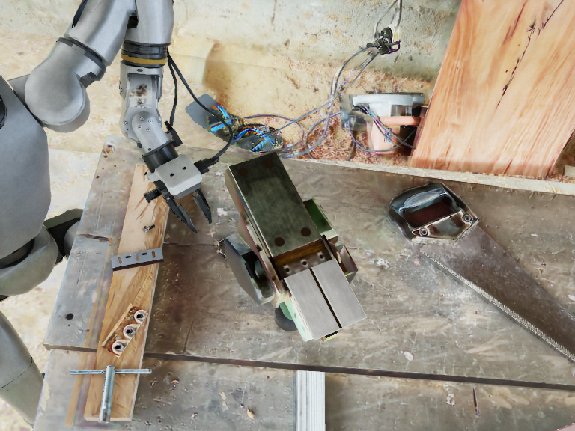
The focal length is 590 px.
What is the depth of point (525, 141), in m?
1.992
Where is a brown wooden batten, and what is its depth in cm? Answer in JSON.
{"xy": [130, 280], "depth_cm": 87.8}
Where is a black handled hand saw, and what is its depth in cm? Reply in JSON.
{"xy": [461, 230], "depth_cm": 100.1}
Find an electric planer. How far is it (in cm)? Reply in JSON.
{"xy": [289, 230], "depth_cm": 80.1}
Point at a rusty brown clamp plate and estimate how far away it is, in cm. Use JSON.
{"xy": [131, 322], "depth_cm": 84.4}
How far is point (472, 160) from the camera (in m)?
2.040
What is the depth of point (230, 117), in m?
1.982
